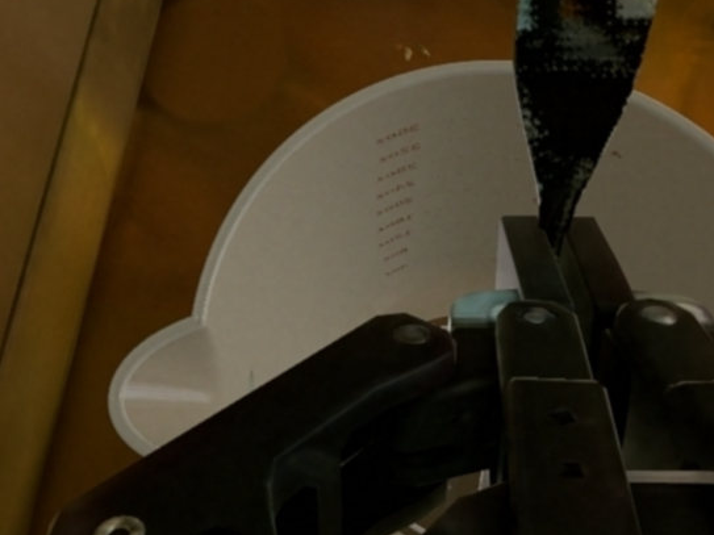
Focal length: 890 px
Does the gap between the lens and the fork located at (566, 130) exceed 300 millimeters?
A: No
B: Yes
A
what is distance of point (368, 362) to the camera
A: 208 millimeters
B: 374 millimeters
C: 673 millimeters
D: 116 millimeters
D
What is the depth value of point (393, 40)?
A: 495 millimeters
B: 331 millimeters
B
